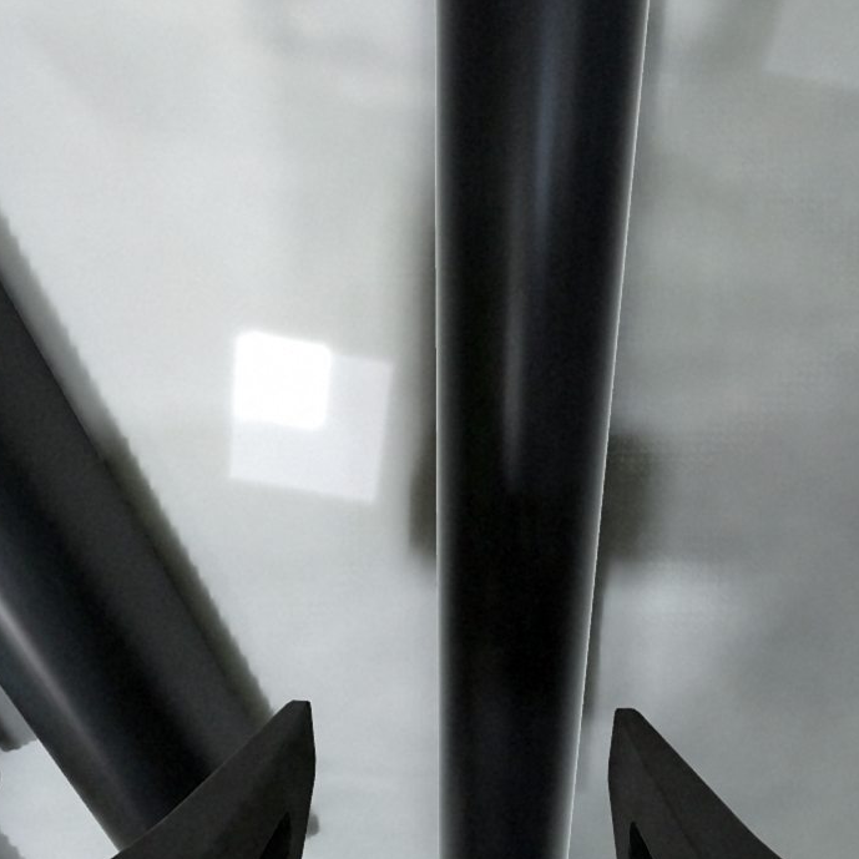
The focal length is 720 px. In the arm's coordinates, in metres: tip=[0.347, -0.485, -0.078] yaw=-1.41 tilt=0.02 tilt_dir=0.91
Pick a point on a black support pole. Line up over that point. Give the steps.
Black support pole: pixel (500, 620)
Where the gripper would land: (465, 662)
Error right in the image ~ 0.006 m
Error up in the image ~ 0.010 m
Image right, in the arm's axes = (cos(yaw), sin(yaw)) = (cos(-1.41), sin(-1.41)) = (0.160, -0.987)
Image up, in the arm's axes = (-sin(yaw), cos(yaw)) = (0.987, 0.160)
Move = error right * image right + error up * image up = 0.006 * (0.160, -0.987) + 0.010 * (0.987, 0.160) = (0.011, -0.004) m
New position = tip + move = (0.347, -0.485) + (0.011, -0.004) = (0.358, -0.489) m
Length of the move = sqrt(0.011**2 + (-0.004)**2) = 0.012 m
Lined up before the move (within 0.02 m)? 0.012 < 0.02, so yes
